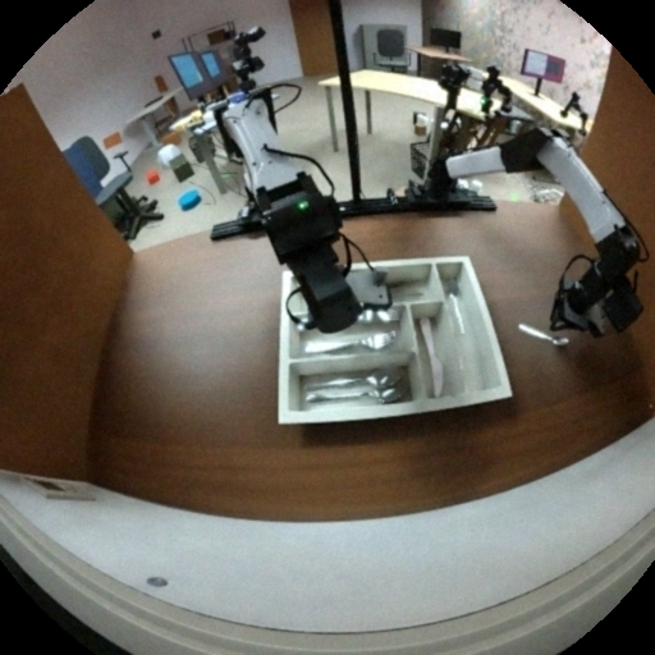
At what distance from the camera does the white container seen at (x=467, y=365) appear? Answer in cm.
51.4 centimeters
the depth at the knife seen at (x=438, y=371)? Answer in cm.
51.0 centimeters
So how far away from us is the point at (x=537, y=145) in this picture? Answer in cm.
28.7 centimeters
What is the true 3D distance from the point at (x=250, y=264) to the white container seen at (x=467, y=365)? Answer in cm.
58.7 centimeters
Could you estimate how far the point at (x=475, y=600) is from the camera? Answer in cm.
10.0 centimeters
